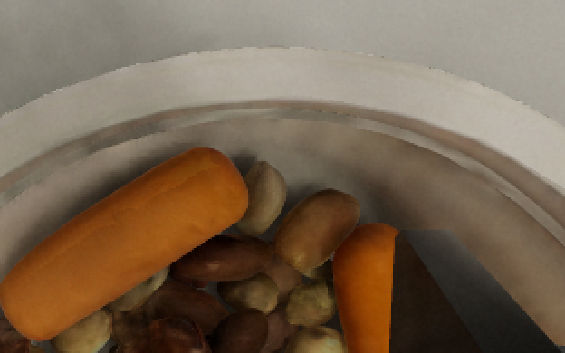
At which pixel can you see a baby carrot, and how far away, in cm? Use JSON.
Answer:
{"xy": [93, 252], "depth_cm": 17.5}

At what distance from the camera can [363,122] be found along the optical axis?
146mm

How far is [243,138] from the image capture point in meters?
0.184

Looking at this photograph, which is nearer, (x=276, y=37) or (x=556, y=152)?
(x=556, y=152)

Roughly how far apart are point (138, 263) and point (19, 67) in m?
0.045

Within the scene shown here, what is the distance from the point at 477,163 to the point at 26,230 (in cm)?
8.4

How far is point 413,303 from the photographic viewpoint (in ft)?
0.347

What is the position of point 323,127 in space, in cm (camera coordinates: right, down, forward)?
(0.7, -0.9, 17.2)

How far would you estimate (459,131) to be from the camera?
0.138 meters

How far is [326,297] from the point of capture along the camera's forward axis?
0.194 meters

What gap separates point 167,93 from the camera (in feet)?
0.433

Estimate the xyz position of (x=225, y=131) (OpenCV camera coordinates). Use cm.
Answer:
(-1.0, -0.8, 17.8)

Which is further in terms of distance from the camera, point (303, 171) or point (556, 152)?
point (303, 171)

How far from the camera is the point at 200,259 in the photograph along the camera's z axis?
0.597 ft

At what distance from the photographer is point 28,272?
0.177 m

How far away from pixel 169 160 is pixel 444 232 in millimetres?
79

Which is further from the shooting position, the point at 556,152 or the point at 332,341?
the point at 332,341
